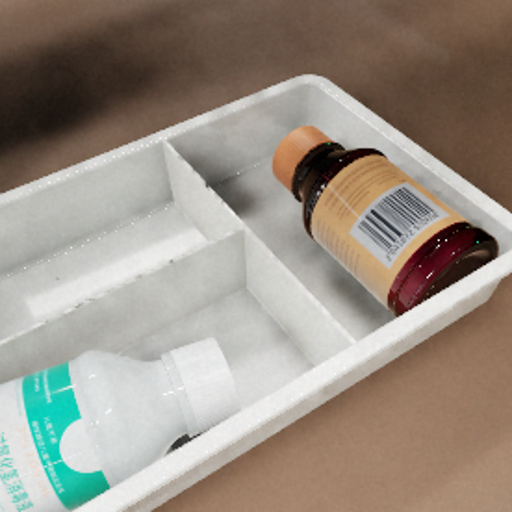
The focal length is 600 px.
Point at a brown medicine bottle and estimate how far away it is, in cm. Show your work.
Pixel: (396, 249)
Edges: (343, 267), (421, 185)
Size in pixels = sqrt((421 - 343)^2 + (267 - 185)^2) = 113 px
Physical size: about 4.1 cm
Distance = focal length * physical size / size in pixels = 600 * 4.1 / 113 = 21.8 cm
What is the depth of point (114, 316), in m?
0.215
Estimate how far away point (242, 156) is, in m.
0.289
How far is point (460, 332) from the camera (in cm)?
23.8
